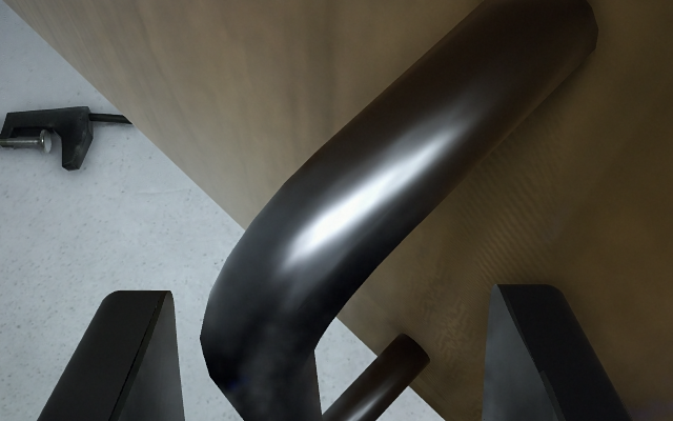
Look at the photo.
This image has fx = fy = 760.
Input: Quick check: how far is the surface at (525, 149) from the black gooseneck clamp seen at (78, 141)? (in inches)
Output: 28.6
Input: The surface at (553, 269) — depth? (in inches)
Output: 3.2
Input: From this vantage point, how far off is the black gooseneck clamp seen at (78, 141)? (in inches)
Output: 29.1
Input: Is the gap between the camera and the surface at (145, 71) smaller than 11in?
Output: Yep
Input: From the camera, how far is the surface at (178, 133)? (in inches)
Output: 6.7
